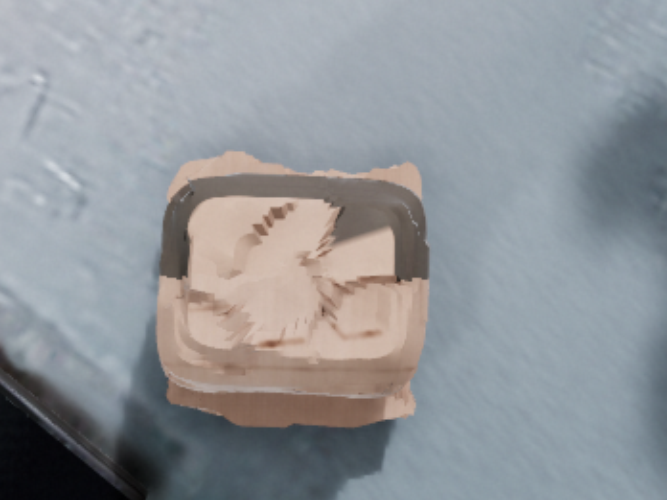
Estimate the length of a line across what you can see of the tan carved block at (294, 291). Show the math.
Actual size ≈ 5.4 cm
Edges: (159, 284), (427, 299)
Size in the image = sqrt((427 - 159)^2 + (299 - 284)^2) = 268 px
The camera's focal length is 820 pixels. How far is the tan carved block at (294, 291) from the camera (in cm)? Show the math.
Depth = focal length * actual size / size in the image = 820 * 5.4 / 268 = 16.5 cm
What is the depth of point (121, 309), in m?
0.240
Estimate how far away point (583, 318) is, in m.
0.243
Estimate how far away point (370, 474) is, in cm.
23.8
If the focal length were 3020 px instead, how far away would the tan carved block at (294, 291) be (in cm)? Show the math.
Depth = focal length * actual size / size in the image = 3020 * 5.4 / 268 = 60.9 cm
